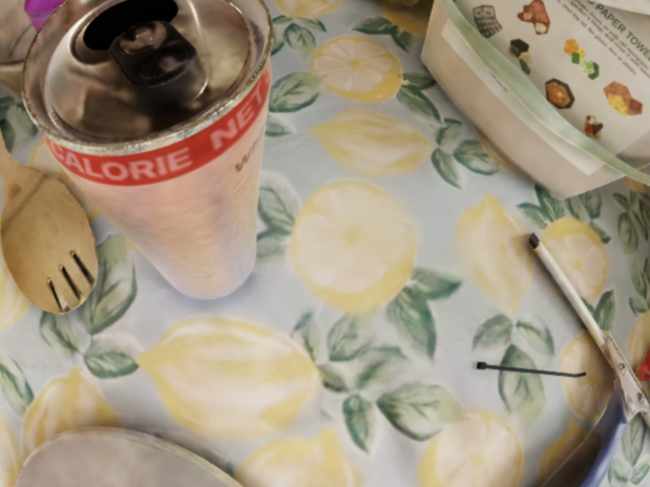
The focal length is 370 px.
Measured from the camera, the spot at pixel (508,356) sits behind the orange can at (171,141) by 157 mm.
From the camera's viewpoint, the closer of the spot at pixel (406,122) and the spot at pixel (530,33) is the spot at pixel (530,33).
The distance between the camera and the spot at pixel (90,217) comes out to 195 mm.
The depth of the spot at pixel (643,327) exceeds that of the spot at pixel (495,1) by 61 mm.
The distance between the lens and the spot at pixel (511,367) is 209 mm.
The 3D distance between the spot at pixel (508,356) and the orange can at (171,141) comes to 229 mm.
